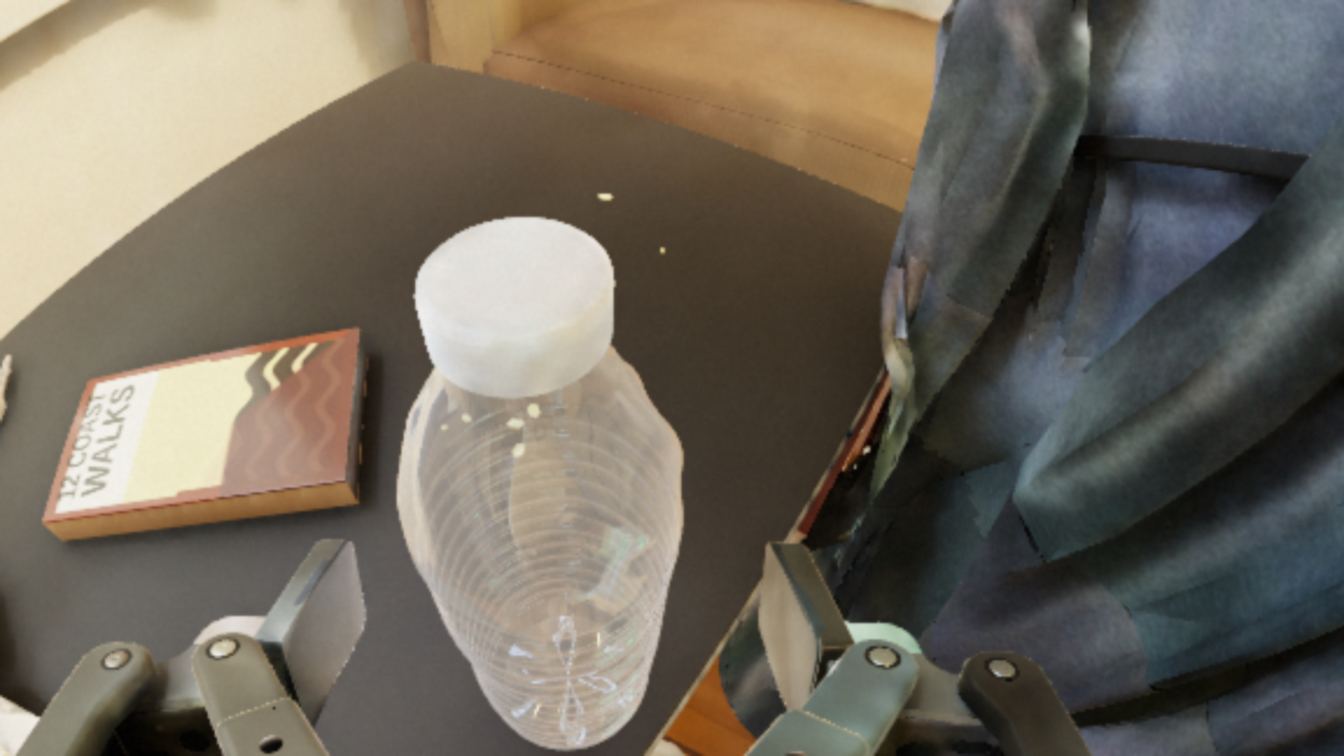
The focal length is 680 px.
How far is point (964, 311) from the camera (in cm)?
26.1
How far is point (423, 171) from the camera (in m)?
0.476
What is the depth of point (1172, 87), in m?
0.153
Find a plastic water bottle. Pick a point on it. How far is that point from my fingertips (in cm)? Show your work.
Where the fingertips would meet: at (562, 552), depth: about 15.0 cm
Plastic water bottle: at (563, 586), depth: about 12.0 cm
Forward = object depth - fingertip depth = 12.0 - 15.0 = -3.0 cm
Right of the fingertips: about 0.2 cm
Down from the fingertips: about 0.2 cm
Straight-line distance = sqrt(forward^2 + right^2 + down^2) = sqrt((-3.0)^2 + 0.2^2 + 0.2^2) = 3.0 cm
